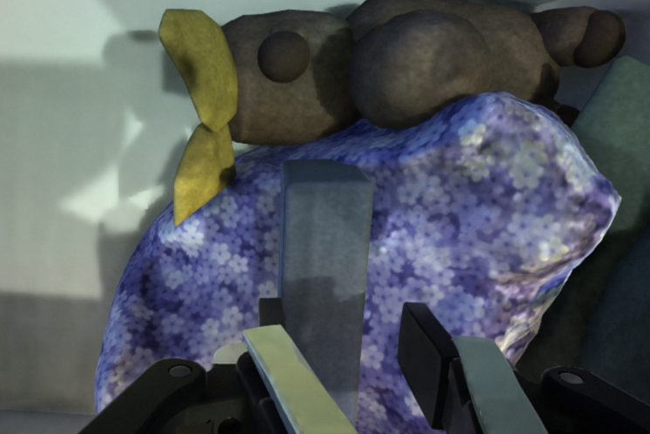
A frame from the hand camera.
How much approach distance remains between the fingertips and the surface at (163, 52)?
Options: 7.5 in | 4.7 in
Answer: 4.7 in
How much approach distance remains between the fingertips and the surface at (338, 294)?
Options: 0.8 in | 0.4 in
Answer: 0.4 in
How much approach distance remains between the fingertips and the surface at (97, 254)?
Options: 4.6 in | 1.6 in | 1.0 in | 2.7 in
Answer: 4.6 in
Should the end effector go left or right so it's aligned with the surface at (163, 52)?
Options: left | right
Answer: left
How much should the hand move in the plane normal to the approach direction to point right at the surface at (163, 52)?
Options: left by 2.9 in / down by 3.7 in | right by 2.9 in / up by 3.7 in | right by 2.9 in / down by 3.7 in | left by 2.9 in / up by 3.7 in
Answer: left by 2.9 in / up by 3.7 in
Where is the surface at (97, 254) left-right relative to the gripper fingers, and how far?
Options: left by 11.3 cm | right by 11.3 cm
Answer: left by 11.3 cm
